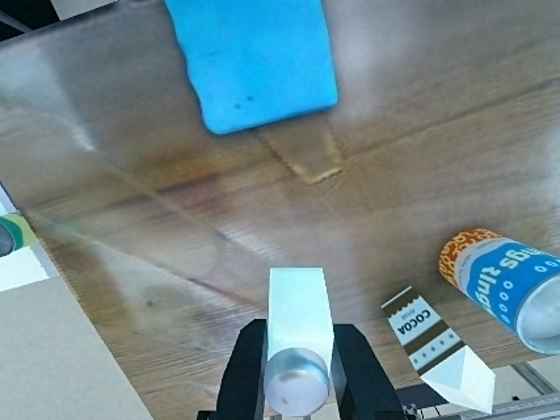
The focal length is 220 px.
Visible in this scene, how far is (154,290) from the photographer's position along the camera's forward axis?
0.798 ft

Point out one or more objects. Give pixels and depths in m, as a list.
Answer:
- blue cylindrical container [555,313]: 0.149 m
- green can [11,239]: 0.332 m
- white salt shaker [306,326]: 0.104 m

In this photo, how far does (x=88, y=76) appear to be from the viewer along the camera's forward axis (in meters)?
0.191

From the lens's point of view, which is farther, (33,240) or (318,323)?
(33,240)

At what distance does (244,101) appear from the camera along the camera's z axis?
0.590 feet

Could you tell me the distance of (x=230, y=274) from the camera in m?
0.235

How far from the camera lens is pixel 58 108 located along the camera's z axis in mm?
198

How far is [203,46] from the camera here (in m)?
0.174

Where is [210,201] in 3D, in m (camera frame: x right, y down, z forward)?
(-0.064, -0.008, 0.214)

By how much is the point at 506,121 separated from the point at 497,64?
4.6 centimetres

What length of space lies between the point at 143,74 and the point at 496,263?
316 millimetres

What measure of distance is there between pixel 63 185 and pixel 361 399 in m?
0.280

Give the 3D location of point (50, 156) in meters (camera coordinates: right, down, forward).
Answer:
(-0.202, -0.047, 0.210)

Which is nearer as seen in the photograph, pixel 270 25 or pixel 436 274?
pixel 270 25

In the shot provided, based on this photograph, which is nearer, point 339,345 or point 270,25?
point 339,345

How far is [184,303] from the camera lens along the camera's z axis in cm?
24.6

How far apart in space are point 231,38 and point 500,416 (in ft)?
1.751

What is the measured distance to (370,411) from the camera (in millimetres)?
73
